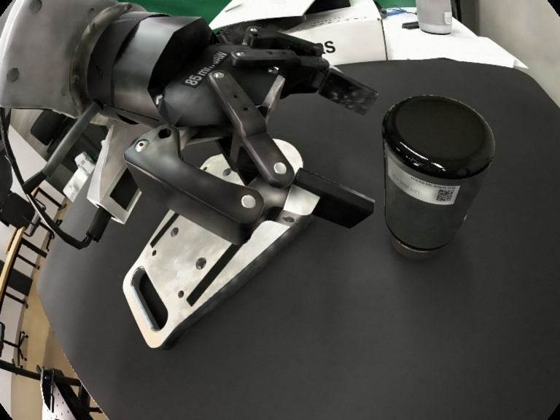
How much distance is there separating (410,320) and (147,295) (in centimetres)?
29.1

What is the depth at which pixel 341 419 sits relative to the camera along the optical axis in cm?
12.1

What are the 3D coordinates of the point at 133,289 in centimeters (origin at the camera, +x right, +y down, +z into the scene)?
(-18.3, 9.9, 24.2)

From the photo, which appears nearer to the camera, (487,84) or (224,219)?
(224,219)

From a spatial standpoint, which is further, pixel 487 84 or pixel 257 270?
pixel 487 84

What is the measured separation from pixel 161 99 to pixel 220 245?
0.531 feet

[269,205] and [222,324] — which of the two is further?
[222,324]

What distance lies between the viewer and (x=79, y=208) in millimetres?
543

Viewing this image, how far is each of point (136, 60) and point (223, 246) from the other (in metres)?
0.18

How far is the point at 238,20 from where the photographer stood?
0.39 metres

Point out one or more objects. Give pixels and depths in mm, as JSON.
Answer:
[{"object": "dark pill bottle", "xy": [444, 163], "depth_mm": 81}]

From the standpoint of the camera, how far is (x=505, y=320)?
0.355ft

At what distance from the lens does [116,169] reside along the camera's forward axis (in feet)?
0.47

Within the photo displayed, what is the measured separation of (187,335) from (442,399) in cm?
23.8

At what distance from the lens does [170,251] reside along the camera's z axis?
25.1 cm

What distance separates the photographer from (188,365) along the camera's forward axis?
18.5 cm

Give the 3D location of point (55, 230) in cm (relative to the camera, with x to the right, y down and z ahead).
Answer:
(-13.8, 1.3, 9.6)

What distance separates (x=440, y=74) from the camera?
288 mm
